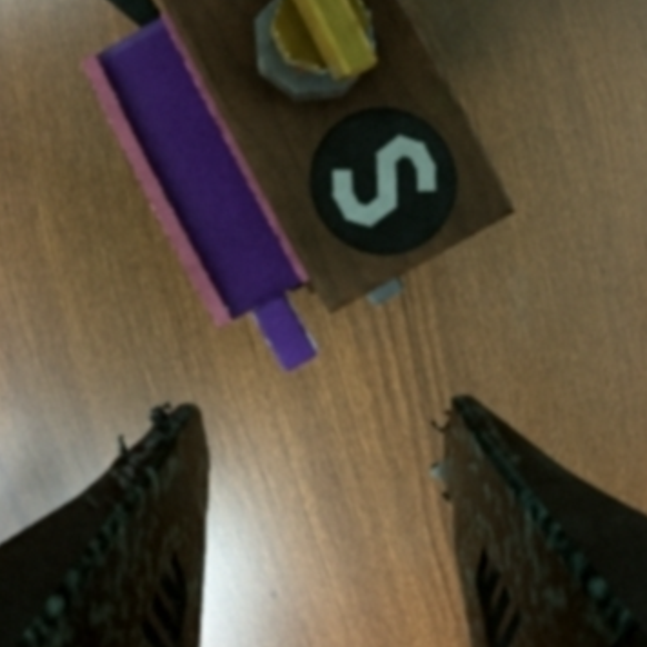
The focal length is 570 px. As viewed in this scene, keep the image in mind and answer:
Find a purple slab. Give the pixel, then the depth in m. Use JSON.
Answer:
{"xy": [179, 124], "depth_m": 0.192}

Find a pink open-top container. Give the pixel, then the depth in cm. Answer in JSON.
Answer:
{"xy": [128, 142], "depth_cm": 18.9}

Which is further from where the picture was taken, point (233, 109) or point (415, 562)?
point (415, 562)

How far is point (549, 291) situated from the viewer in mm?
322

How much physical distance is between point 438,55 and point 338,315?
0.530 ft

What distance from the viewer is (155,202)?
0.19m

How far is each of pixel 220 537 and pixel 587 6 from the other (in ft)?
1.35

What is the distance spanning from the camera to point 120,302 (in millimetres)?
307

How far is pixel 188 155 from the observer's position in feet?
0.64

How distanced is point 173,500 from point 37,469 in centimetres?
29.7

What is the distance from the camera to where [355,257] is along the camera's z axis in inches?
5.52

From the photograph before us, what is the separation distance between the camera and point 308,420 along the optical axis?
1.065 ft

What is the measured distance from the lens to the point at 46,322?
30.6 cm

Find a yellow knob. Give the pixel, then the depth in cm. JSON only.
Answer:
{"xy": [308, 28], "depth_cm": 10.9}

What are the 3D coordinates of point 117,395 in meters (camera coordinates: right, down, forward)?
(-0.121, 0.043, 0.315)

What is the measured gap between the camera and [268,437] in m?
0.33

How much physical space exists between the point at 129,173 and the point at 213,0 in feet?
0.61

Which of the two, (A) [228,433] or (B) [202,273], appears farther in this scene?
(A) [228,433]

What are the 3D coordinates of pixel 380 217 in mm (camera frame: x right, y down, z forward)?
(14, -27, 139)

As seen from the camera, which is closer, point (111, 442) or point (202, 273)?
point (202, 273)
